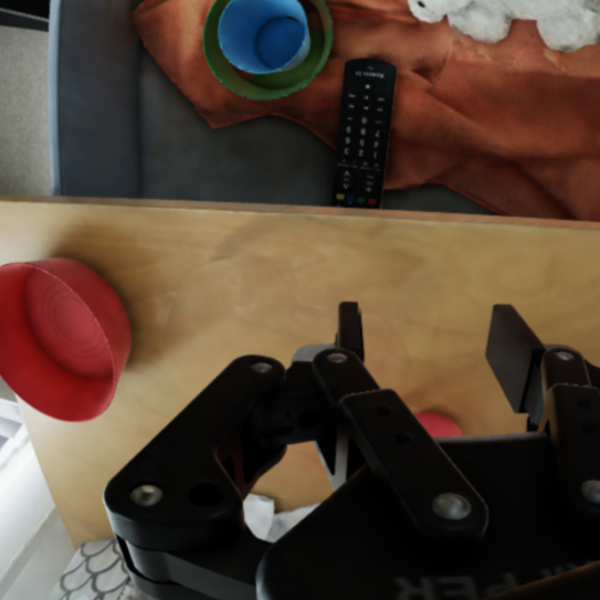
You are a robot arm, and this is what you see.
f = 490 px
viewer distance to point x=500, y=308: 15 cm
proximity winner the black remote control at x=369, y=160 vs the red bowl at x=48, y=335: The red bowl
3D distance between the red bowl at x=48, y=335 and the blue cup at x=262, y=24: 34 cm
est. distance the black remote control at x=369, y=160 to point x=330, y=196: 7 cm
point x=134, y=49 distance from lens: 46 cm
